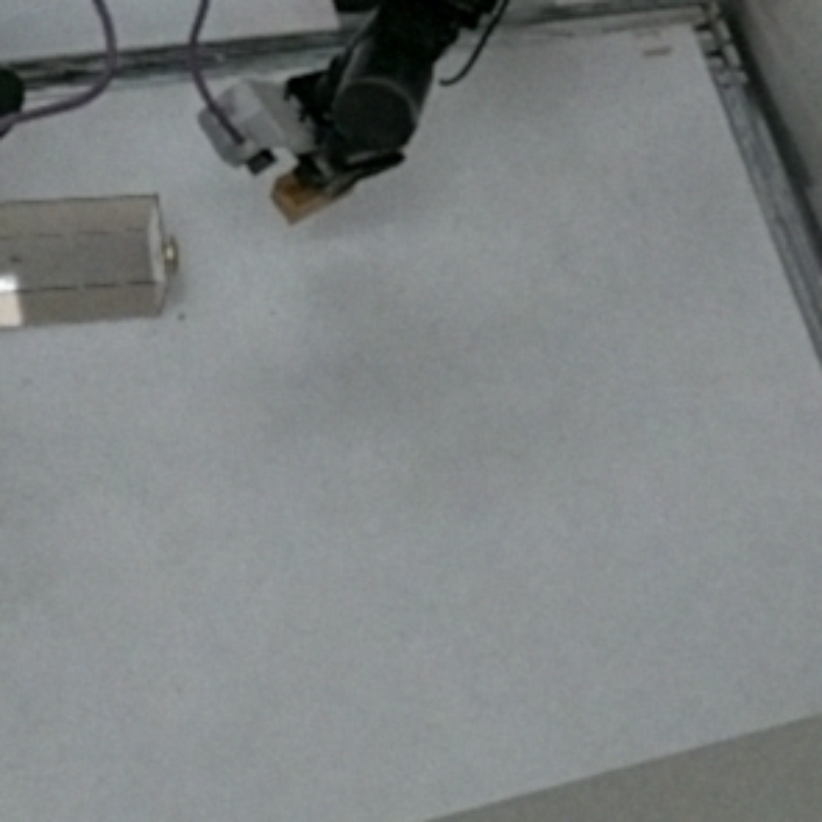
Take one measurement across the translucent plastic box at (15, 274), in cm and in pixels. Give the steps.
True size: about 9.1 cm
Edge pixels: (10, 204), (19, 325)
Size in pixels = sqrt((19 - 10)^2 + (325 - 204)^2) = 121 px
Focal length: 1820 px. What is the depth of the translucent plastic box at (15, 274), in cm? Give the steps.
Distance from the camera = focal length * true size / size in pixels = 1820 * 9.1 / 121 = 136.9 cm
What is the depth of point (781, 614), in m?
1.43
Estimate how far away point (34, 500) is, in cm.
131.5
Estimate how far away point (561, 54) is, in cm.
163.7
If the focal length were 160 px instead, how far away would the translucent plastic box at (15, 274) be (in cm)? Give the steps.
Distance from the camera = focal length * true size / size in pixels = 160 * 9.1 / 121 = 12.0 cm
